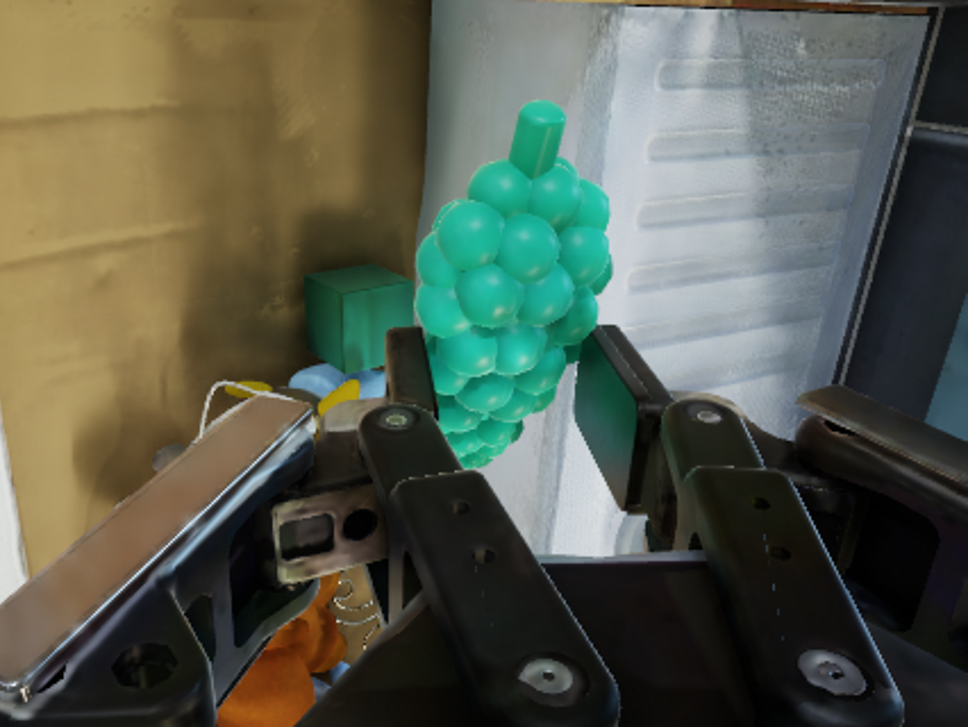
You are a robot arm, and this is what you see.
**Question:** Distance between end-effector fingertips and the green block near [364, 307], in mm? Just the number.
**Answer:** 121

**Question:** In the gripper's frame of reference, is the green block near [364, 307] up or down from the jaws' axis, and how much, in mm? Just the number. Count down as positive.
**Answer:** 32

